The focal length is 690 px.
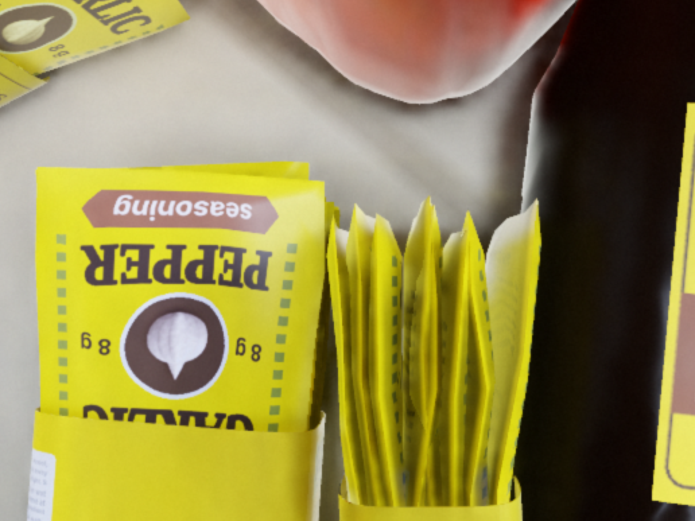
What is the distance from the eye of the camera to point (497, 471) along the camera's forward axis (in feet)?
0.42

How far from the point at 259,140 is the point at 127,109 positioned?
4.0 centimetres

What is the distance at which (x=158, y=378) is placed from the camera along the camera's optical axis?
0.15 m

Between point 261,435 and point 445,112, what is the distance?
0.331 feet

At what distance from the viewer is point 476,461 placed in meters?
0.12

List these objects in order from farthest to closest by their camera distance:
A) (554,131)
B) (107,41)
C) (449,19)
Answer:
(107,41) > (554,131) > (449,19)

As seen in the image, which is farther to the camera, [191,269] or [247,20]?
[247,20]

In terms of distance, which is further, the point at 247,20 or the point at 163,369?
the point at 247,20

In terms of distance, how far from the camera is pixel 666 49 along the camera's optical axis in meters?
0.13

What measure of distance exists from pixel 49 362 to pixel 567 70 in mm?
134

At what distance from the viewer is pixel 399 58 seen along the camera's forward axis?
14.8cm

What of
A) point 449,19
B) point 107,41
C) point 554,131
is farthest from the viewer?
point 107,41

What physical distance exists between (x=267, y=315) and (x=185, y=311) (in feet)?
0.06

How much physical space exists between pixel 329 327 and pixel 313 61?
0.08m

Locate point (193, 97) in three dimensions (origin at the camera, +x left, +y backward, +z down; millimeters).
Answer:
(44, -199, -47)

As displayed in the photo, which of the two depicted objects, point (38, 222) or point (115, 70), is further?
point (115, 70)

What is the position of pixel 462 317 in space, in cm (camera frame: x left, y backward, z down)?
(-2.1, -12.6, 1.0)

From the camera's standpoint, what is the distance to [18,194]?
20.3 centimetres

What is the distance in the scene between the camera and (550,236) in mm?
144

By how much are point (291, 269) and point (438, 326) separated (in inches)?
1.57

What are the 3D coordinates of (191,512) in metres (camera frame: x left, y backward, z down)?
(0.035, -0.153, 0.056)

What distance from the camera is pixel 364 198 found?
19.3cm

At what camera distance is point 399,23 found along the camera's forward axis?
131mm
